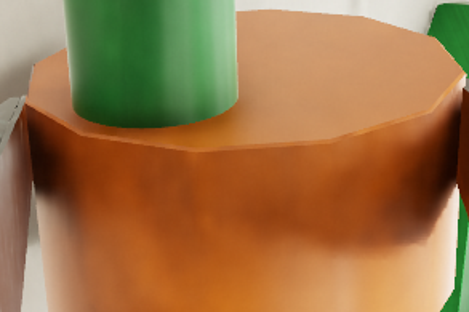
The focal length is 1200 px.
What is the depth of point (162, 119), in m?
0.115
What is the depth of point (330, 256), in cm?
11.4
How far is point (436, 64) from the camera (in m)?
0.127
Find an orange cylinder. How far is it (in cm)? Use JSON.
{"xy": [172, 221], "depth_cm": 11.4}
